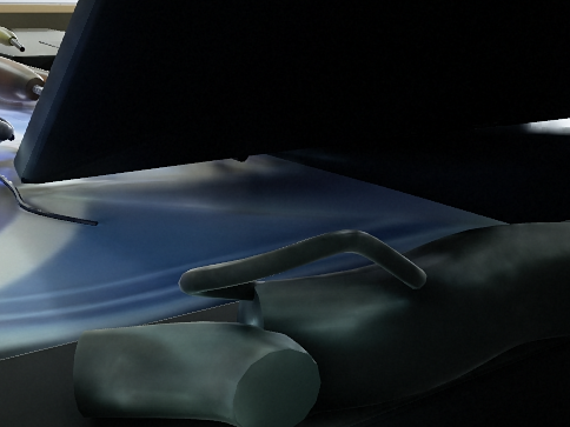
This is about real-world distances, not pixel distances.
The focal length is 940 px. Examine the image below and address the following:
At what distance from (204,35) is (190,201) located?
0.089m

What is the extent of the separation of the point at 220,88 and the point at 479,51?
19.7 centimetres

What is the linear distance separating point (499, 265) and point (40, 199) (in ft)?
0.885

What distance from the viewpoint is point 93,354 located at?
23.1 centimetres

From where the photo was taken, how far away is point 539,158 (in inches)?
25.89

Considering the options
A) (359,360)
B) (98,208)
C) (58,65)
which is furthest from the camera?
(98,208)

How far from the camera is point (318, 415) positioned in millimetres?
248

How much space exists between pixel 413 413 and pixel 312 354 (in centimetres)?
4.2

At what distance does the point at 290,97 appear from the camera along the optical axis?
527 mm

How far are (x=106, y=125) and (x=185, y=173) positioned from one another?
0.302 ft

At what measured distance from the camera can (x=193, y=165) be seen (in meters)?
0.570

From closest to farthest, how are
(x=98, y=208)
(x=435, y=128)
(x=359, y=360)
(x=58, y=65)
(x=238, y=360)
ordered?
1. (x=238, y=360)
2. (x=359, y=360)
3. (x=58, y=65)
4. (x=98, y=208)
5. (x=435, y=128)

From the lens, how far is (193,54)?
0.448m

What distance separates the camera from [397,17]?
51.2 cm

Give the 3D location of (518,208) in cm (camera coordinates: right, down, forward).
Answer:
(12.9, -0.3, 51.9)

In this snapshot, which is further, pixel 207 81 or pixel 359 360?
pixel 207 81

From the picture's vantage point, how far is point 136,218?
0.449 meters

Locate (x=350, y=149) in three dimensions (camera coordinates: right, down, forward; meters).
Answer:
(0.045, -0.044, 0.651)

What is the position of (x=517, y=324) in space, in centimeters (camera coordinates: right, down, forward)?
(6.7, 3.2, 27.2)

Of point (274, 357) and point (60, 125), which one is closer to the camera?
point (274, 357)

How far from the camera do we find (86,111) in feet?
1.455

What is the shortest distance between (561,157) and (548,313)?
1.327ft

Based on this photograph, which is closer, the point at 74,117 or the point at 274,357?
the point at 274,357
